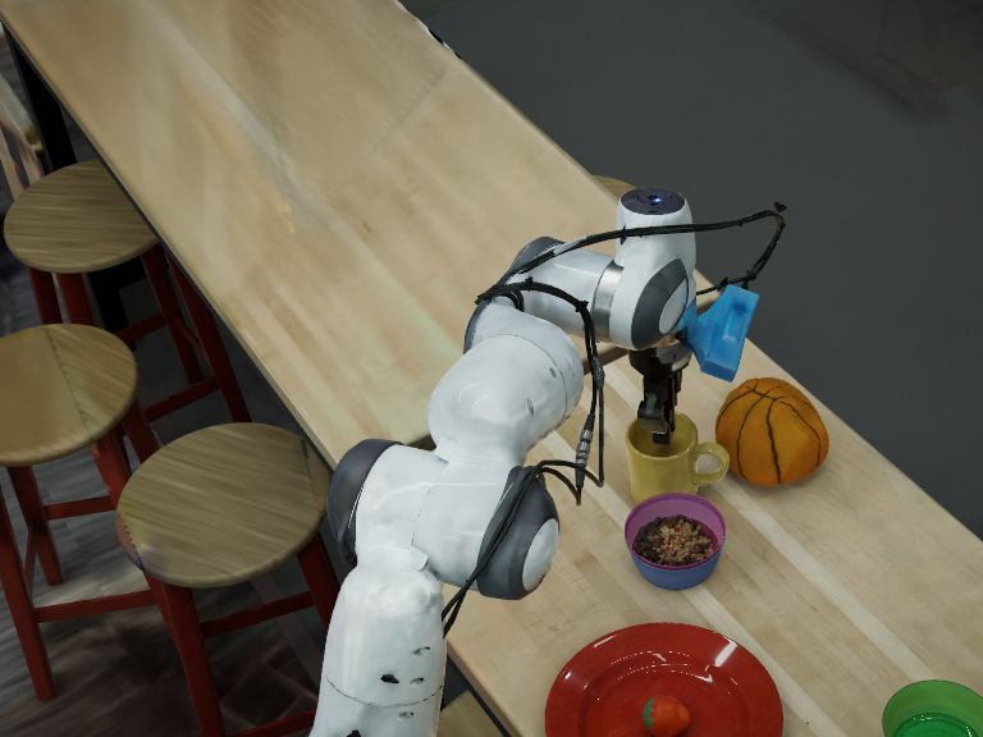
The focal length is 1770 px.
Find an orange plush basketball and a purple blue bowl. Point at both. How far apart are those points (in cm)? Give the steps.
Orange plush basketball: at (751, 424), depth ~ 215.0 cm
Purple blue bowl: at (677, 502), depth ~ 214.2 cm
Gap across the image ~ 13.1 cm
Depth gap = 215.0 - 214.2 = 0.8 cm
Total distance = sqrt(gap across the image**2 + depth gap**2) = sqrt(13.1**2 + 0.8**2) = 13.1 cm
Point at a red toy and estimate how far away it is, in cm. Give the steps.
Pixel: (673, 715)
Edge pixels: (648, 701), (679, 731)
Size in pixels = sqrt((679 - 648)**2 + (731 - 701)**2) = 43 px
Actual size ~ 4.6 cm
Depth = focal length * actual size / size in pixels = 1770 * 4.6 / 43 = 189.3 cm
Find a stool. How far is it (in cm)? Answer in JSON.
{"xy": [68, 243], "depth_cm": 324.3}
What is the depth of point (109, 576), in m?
3.467
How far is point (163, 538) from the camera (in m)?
2.676
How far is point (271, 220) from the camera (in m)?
2.704
